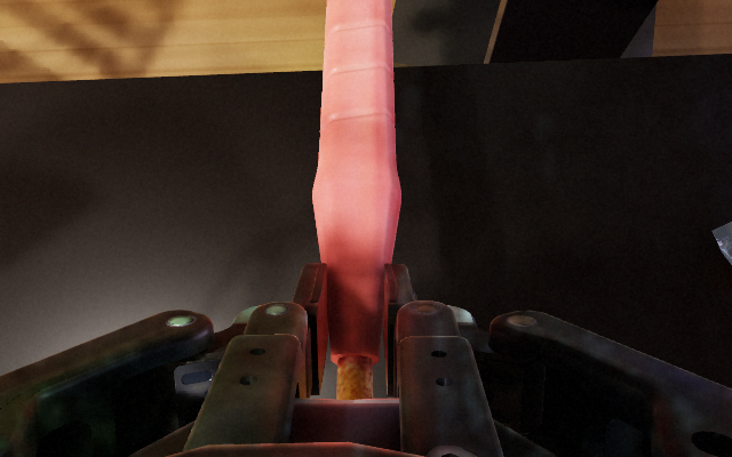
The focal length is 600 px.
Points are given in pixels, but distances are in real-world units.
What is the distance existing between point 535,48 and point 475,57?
1.502ft

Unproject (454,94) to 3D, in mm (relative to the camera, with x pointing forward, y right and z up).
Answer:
(312, 46, 70)

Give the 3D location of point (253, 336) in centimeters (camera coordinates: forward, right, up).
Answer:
(9.8, -1.8, -1.8)

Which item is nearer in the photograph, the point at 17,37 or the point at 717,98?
the point at 717,98

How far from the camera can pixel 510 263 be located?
28.6 cm

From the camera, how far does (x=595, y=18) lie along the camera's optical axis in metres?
0.554

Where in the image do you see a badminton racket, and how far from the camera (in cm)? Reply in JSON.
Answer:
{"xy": [360, 32], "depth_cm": 20.3}

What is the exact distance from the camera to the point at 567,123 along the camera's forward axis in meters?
0.305

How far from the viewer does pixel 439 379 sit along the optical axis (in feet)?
0.280

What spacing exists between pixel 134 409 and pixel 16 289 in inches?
8.58

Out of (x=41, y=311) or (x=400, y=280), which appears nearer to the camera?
(x=400, y=280)

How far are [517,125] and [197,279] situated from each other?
0.582 ft

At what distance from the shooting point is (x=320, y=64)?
1176 mm

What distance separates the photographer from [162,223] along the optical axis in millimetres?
298

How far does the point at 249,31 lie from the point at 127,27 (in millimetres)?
251

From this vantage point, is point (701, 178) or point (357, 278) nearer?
point (357, 278)

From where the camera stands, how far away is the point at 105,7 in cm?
123.1

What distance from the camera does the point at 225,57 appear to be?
46.79 inches
